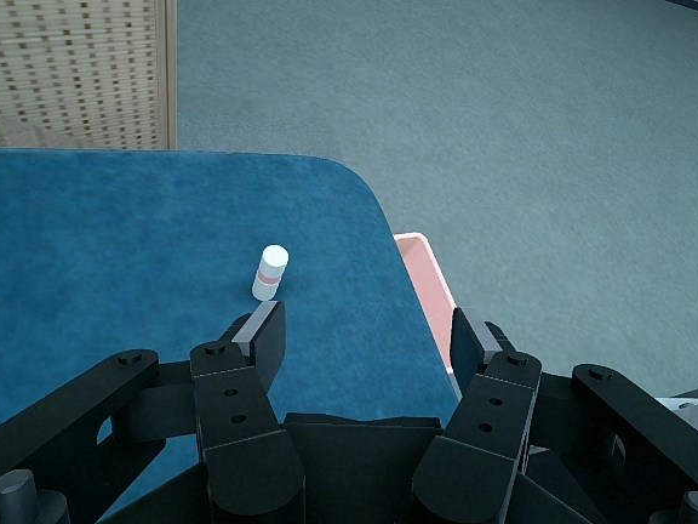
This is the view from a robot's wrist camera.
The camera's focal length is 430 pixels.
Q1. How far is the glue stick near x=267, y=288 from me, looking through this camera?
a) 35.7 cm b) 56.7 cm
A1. a

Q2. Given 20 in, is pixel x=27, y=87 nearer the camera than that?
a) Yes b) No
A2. b

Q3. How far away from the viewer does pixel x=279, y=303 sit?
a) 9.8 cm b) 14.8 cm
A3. b

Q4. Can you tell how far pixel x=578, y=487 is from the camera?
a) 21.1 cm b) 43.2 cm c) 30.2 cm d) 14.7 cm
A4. b

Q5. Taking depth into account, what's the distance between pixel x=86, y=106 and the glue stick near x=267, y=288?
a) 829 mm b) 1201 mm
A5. a

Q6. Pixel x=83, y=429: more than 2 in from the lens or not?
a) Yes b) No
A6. a

